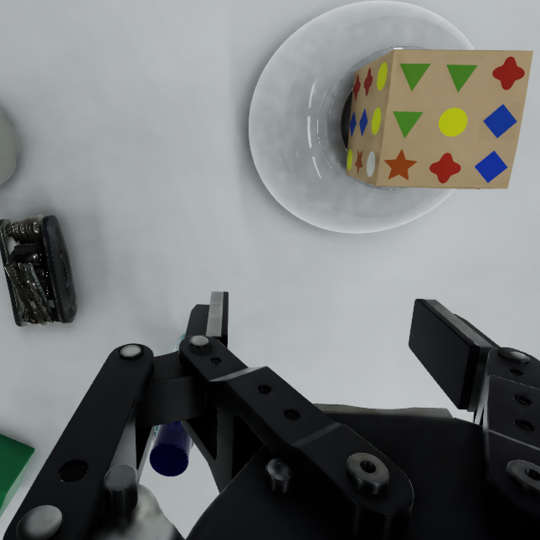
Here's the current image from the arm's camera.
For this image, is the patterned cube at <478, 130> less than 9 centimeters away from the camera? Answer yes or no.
no
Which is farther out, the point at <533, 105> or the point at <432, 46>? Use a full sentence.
Given the point at <533, 105> and the point at <432, 46>, the farther one from the lens is the point at <533, 105>.
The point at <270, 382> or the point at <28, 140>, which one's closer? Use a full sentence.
Between the point at <28, 140> and the point at <270, 382>, the one that comes first in depth is the point at <270, 382>.
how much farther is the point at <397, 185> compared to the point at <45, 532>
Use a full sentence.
With the point at <45, 532> set to zero depth, the point at <397, 185> sits at 11.4 centimeters.
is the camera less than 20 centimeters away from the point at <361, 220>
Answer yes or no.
no
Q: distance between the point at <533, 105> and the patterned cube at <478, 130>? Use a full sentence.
As the crow flies, the point at <533, 105> to the patterned cube at <478, 130> is 17.7 centimeters.
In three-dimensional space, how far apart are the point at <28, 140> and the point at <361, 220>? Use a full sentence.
The actual distance between the point at <28, 140> and the point at <361, 220> is close to 24.8 centimeters.
